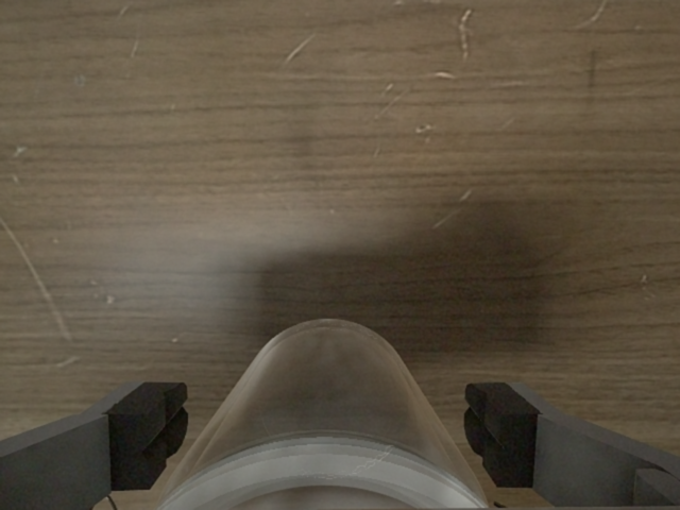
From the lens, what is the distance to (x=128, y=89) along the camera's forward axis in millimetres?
126

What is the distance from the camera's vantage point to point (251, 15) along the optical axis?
0.124 meters

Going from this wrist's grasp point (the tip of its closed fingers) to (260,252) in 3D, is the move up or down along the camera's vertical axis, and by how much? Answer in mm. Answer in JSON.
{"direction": "up", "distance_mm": 44}

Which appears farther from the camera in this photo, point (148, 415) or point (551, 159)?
point (551, 159)

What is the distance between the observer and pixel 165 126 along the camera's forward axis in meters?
0.127

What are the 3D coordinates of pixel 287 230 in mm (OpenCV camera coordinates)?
(-24, -11, 132)

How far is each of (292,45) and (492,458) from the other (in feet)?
0.524

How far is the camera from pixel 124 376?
0.443 feet

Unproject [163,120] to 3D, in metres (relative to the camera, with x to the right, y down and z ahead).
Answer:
(-0.077, -0.058, 0.127)

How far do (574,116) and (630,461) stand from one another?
0.137 meters

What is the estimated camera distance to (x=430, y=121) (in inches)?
5.10

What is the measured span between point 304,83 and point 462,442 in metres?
0.182

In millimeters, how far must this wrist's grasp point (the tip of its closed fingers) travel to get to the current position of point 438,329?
73

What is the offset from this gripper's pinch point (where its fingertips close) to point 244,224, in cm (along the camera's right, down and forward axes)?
(-3.9, -5.6, 4.7)

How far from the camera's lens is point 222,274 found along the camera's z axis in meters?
0.133

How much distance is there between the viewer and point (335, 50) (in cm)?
12.6

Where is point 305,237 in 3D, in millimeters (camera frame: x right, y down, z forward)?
(-16, -8, 132)

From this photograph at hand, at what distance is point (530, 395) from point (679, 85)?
6.41 inches

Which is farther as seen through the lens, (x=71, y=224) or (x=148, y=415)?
(x=71, y=224)

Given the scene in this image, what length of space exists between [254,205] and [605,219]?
16.1 cm

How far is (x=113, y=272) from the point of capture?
131 mm

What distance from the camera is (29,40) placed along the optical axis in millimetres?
123

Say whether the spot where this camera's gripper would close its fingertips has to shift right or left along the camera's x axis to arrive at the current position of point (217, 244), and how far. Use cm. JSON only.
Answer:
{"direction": "left", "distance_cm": 5.2}
